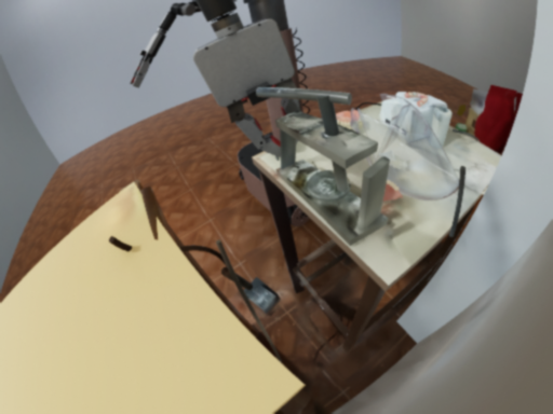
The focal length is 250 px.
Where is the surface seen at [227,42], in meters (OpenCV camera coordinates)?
(-0.076, -0.254, 0.317)

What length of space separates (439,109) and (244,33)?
0.402 m

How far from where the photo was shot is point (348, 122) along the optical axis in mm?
489

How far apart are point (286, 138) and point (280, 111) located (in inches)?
25.69

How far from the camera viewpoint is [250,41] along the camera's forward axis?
0.324 m

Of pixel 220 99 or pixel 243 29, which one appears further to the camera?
pixel 220 99

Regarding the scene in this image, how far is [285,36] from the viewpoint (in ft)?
2.503

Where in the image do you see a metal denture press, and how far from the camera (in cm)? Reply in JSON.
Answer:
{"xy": [328, 204], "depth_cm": 37.1}

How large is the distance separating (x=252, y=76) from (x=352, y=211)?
27.1cm

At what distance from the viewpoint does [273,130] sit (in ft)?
3.599

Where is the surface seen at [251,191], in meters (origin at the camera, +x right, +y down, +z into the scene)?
(-0.135, -0.084, 1.310)

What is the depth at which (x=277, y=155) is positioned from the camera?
1.628 ft

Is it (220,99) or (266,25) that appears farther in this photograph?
(220,99)

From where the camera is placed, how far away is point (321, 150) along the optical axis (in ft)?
0.945

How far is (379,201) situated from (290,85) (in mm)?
249

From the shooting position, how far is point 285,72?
37.5 cm

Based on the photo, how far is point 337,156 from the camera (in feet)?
0.866
